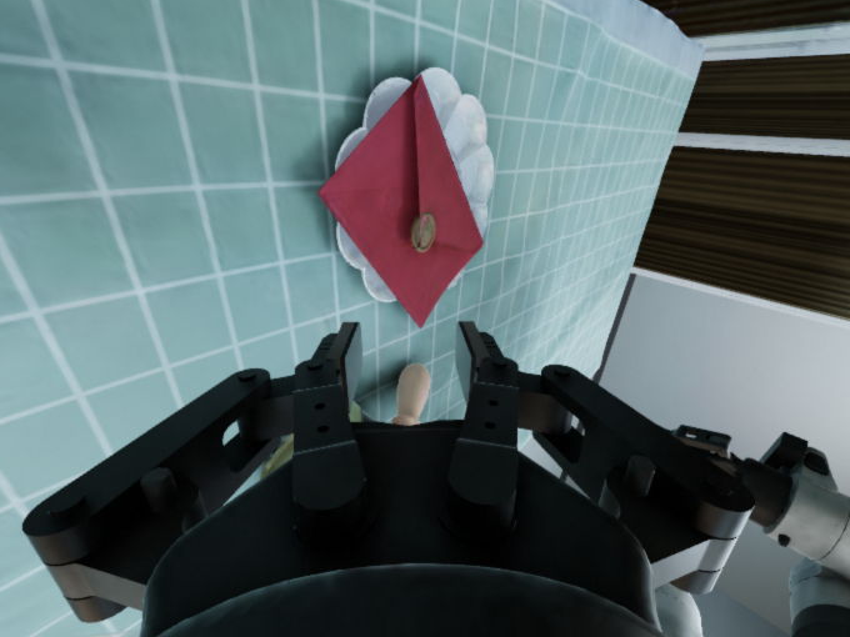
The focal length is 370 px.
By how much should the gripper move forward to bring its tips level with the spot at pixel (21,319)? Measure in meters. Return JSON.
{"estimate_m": 0.020}
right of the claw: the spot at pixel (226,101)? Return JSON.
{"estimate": false}
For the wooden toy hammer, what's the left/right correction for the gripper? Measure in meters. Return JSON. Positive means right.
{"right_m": 0.002}
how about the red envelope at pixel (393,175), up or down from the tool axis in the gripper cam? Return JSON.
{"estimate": "up"}
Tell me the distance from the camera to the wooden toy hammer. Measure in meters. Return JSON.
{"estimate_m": 0.344}
